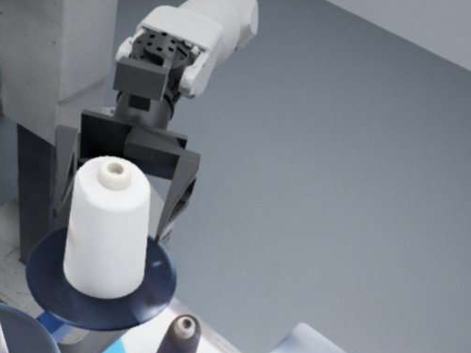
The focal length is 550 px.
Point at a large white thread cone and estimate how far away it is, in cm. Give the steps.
Position in the image: (100, 221)
Opposite edges: (69, 224), (147, 231)
Apparent span = sqrt((147 - 69)**2 + (231 - 224)**2) = 78 px
Real span ~ 6.6 cm
Depth = focal length * real span / apparent span = 550 * 6.6 / 78 = 46.5 cm
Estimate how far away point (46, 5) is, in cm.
98.7
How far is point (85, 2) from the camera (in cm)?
100.2
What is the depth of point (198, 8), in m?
0.76
